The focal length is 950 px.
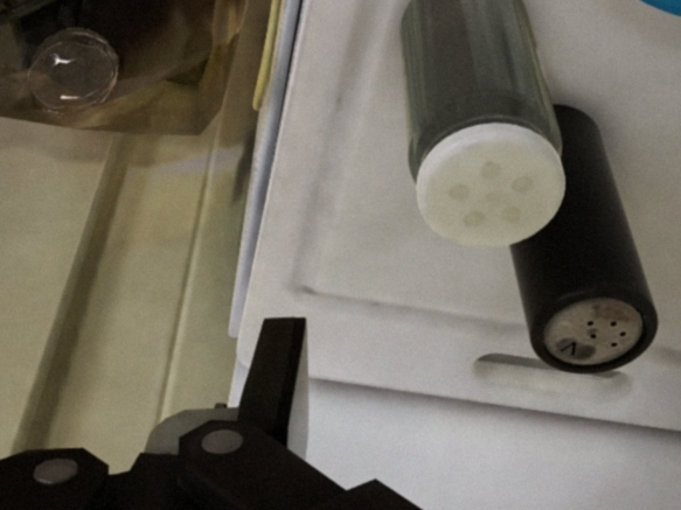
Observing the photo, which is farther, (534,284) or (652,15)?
(652,15)

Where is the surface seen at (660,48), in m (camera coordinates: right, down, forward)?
(0.109, -0.070, 0.320)

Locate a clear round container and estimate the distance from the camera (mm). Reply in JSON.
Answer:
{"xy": [58, 83], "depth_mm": 484}

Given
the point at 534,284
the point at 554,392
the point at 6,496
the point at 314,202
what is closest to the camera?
the point at 6,496

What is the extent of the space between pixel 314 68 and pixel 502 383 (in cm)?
18.8

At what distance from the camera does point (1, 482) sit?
0.346ft

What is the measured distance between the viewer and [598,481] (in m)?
0.45

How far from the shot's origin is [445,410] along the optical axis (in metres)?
0.45

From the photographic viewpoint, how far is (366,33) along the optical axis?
321mm

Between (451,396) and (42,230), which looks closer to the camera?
(451,396)

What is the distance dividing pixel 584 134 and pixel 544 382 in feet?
0.53

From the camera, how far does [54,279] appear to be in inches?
22.27

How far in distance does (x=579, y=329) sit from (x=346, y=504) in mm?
198

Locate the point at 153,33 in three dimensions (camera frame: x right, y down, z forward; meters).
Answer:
(-0.102, -0.121, 0.520)

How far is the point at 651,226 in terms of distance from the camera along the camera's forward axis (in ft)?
1.22

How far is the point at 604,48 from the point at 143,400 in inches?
13.05

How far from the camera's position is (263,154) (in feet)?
1.45

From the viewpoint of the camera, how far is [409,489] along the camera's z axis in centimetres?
43.5
